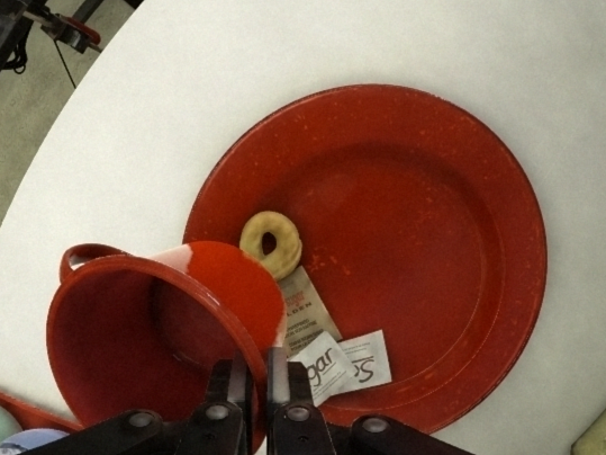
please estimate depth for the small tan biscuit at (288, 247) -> about 0.214 metres
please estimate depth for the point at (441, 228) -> about 0.225 metres
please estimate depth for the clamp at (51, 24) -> about 0.223 metres
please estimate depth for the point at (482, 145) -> about 0.200 metres
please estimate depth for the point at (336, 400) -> about 0.235 metres
